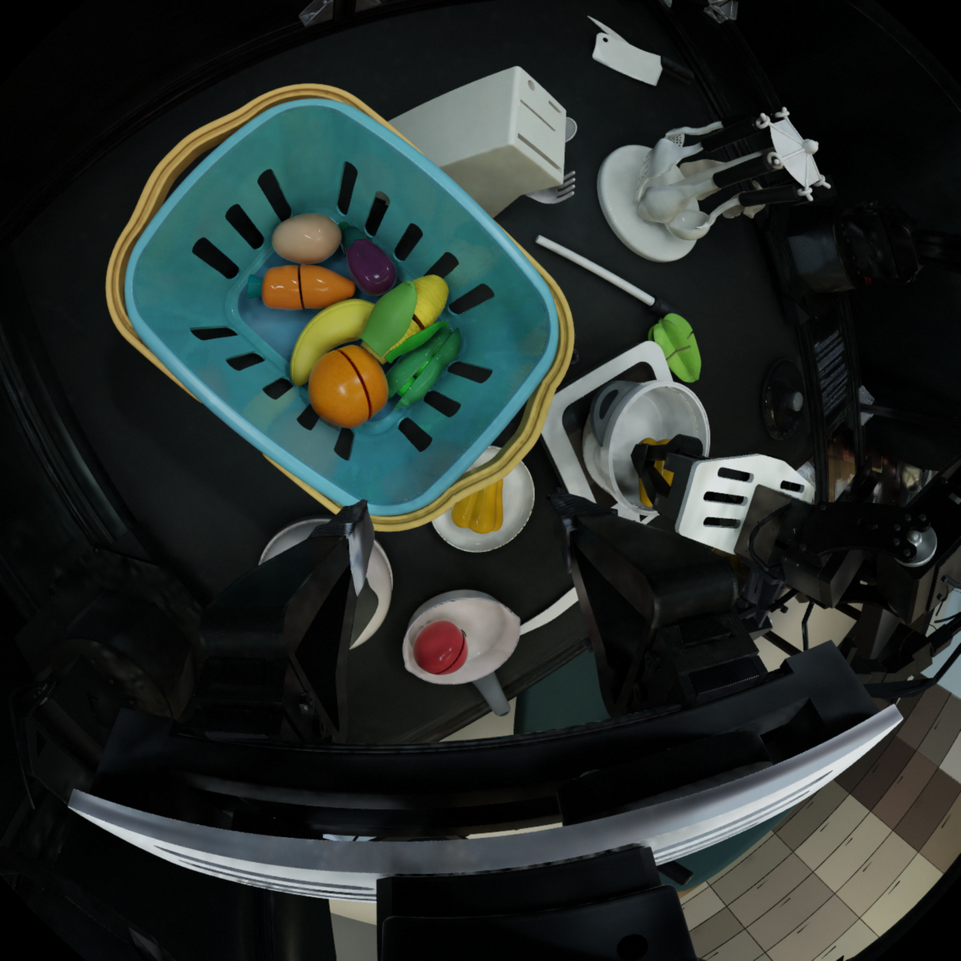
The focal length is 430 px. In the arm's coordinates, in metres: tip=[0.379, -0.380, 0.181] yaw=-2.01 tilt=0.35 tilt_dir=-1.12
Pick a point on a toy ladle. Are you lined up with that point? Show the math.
Toy ladle: pixel (680, 226)
Where the gripper would land: (396, 427)
Gap right in the picture ≈ 0.288 m
Gap up in the picture ≈ 0.189 m
Picture right, in the arm's axes = (cos(yaw), sin(yaw)) = (cos(-2.01), sin(-2.01)) = (-0.425, -0.905)
Picture up, in the arm's axes = (-sin(yaw), cos(yaw)) = (0.905, -0.425)
Move = gap right × picture right + gap up × picture up = 0.288 × (-0.425, -0.905) + 0.189 × (0.905, -0.425) = (0.049, -0.341) m
Target = tip + move = (0.379, -0.380) + (0.049, -0.341) = (0.428, -0.721) m
Distance to move = √(0.049² + (-0.341)²) = 0.345 m
Lined up (within 0.02 m)? 0.345 ≥ 0.02, so no
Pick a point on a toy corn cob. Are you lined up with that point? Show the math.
Toy corn cob: pixel (387, 328)
Where the gripper would land: (396, 427)
Gap right in the picture ≈ -0.005 m
Gap up in the picture ≈ 0.077 m
Picture right, in the arm's axes = (cos(yaw), sin(yaw)) = (cos(-2.01), sin(-2.01)) = (-0.425, -0.905)
Picture up, in the arm's axes = (-sin(yaw), cos(yaw)) = (0.905, -0.425)
Move = gap right × picture right + gap up × picture up = -0.005 × (-0.425, -0.905) + 0.077 × (0.905, -0.425) = (0.072, -0.028) m
Target = tip + move = (0.379, -0.380) + (0.072, -0.028) = (0.451, -0.408) m
Distance to move = √(0.072² + (-0.028)²) = 0.077 m
Lined up (within 0.02 m)? 0.077 ≥ 0.02, so no
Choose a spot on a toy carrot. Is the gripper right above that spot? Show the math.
Toy carrot: pixel (286, 278)
Where the gripper would land: (396, 427)
Gap right in the picture ≈ -0.076 m
Gap up in the picture ≈ 0.124 m
Picture right, in the arm's axes = (cos(yaw), sin(yaw)) = (cos(-2.01), sin(-2.01)) = (-0.425, -0.905)
Picture up, in the arm's axes = (-sin(yaw), cos(yaw)) = (0.905, -0.425)
Move = gap right × picture right + gap up × picture up = -0.076 × (-0.425, -0.905) + 0.124 × (0.905, -0.425) = (0.145, 0.016) m
Target = tip + move = (0.379, -0.380) + (0.145, 0.016) = (0.524, -0.364) m
Distance to move = √(0.145² + 0.016²) = 0.146 m
Lined up (within 0.02 m)? 0.146 ≥ 0.02, so no
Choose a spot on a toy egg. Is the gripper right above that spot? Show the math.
Toy egg: pixel (302, 235)
Where the gripper would land: (396, 427)
Gap right in the picture ≈ -0.063 m
Gap up in the picture ≈ 0.155 m
Picture right, in the arm's axes = (cos(yaw), sin(yaw)) = (cos(-2.01), sin(-2.01)) = (-0.425, -0.905)
Picture up, in the arm's axes = (-sin(yaw), cos(yaw)) = (0.905, -0.425)
Move = gap right × picture right + gap up × picture up = -0.063 × (-0.425, -0.905) + 0.155 × (0.905, -0.425) = (0.167, -0.009) m
Target = tip + move = (0.379, -0.380) + (0.167, -0.009) = (0.546, -0.389) m
Distance to move = √(0.167² + (-0.009)²) = 0.167 m
Lined up (within 0.02 m)? 0.167 ≥ 0.02, so no
